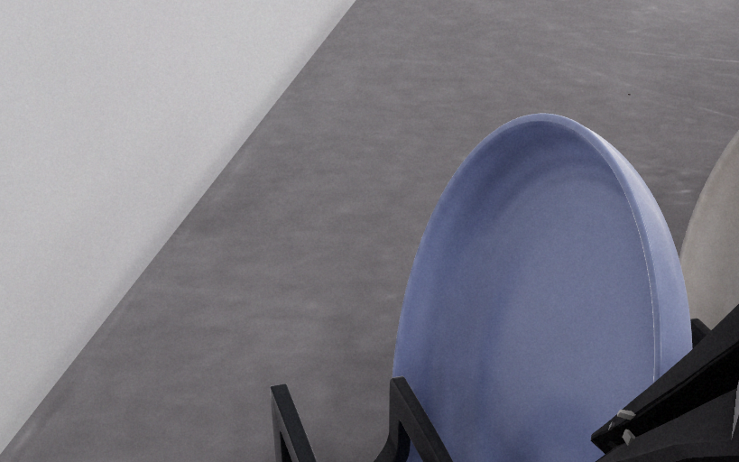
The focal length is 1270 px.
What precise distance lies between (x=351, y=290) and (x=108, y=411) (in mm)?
164

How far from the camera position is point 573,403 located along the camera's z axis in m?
0.47

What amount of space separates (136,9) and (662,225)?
454mm

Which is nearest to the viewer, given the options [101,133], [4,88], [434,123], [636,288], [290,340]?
[636,288]

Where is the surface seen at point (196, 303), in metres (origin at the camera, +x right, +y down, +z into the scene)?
(-0.099, 0.042, 0.724)

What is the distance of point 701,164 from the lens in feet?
2.80

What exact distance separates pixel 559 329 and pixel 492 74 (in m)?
0.55

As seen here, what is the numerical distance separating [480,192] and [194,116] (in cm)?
39.4

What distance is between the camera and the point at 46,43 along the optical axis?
0.66 metres

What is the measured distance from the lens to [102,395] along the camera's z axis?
0.65 m

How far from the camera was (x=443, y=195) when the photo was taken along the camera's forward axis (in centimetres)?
53.5

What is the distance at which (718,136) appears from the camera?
35.02 inches

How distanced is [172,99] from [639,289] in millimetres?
469

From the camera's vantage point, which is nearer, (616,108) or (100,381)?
(100,381)

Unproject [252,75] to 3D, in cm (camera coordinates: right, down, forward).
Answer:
(-9.2, -12.3, 99.9)

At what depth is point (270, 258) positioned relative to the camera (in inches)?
30.18

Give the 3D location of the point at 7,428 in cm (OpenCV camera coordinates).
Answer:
(-18.8, 10.2, 65.2)

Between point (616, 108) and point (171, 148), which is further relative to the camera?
point (616, 108)

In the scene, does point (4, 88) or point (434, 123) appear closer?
point (4, 88)

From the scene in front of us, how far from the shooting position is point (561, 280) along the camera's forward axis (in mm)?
490

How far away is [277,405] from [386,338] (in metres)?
0.18

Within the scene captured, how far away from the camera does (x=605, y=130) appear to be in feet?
2.98

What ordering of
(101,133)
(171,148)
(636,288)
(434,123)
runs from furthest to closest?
(434,123) > (171,148) > (101,133) > (636,288)
